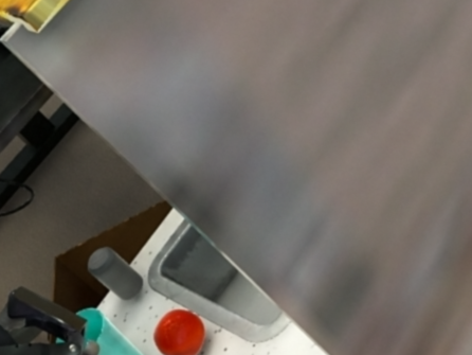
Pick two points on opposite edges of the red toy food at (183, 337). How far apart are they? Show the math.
Physical span ≈ 4.1 cm
Endpoints: (157, 324), (202, 346)
Apparent span = √((202 - 157)² + (346 - 324)²) = 50 px
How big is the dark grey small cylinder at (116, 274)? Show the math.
Physical span ≈ 5.6 cm
Endpoints: (93, 254), (138, 293)
Apparent span = √((138 - 93)² + (293 - 254)²) = 60 px
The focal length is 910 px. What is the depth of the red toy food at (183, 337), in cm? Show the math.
Distance = focal length × physical span / apparent span = 910 × 4.1 / 50 = 74.6 cm
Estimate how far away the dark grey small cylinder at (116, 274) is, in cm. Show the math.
Distance = focal length × physical span / apparent span = 910 × 5.6 / 60 = 84.9 cm
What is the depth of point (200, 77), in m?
0.40
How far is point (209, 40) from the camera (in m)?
0.40
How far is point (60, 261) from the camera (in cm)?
159.8
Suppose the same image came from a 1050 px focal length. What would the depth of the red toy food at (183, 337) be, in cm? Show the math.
Distance = focal length × physical span / apparent span = 1050 × 4.1 / 50 = 86.1 cm
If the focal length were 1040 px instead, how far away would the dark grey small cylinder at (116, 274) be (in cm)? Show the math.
Distance = focal length × physical span / apparent span = 1040 × 5.6 / 60 = 97.1 cm
